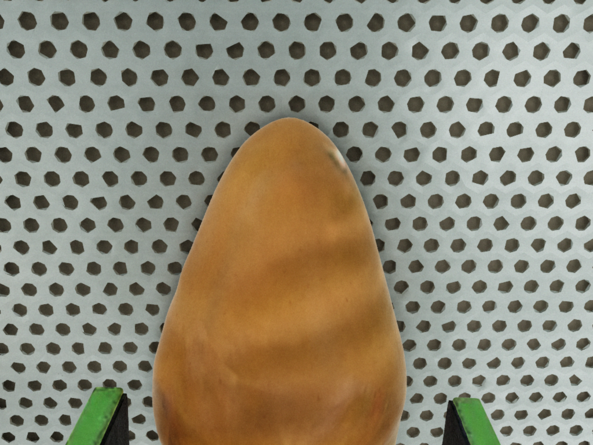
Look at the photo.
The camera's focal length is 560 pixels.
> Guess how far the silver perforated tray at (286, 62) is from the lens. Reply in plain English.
From the viewpoint of this photo, the silver perforated tray at (286, 62) is 147 mm away.
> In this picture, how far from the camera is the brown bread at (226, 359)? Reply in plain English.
The brown bread at (226, 359) has a depth from the camera of 134 mm.
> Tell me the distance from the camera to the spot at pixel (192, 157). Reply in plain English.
The spot at pixel (192, 157) sits 155 mm from the camera.
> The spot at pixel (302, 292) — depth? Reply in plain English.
The z-distance from the camera to the spot at pixel (302, 292) is 130 mm.
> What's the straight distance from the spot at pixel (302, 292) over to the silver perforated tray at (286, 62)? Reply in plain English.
As the crow flies, the spot at pixel (302, 292) to the silver perforated tray at (286, 62) is 61 mm.
